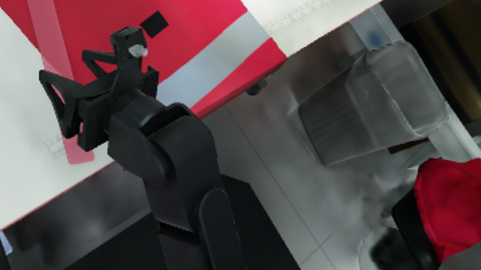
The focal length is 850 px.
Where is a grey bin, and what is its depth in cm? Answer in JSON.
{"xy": [356, 100], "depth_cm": 199.7}
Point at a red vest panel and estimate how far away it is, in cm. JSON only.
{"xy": [176, 2], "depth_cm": 115.2}
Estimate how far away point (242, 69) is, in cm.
116.8
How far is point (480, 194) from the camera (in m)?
1.94
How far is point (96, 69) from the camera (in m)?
0.96
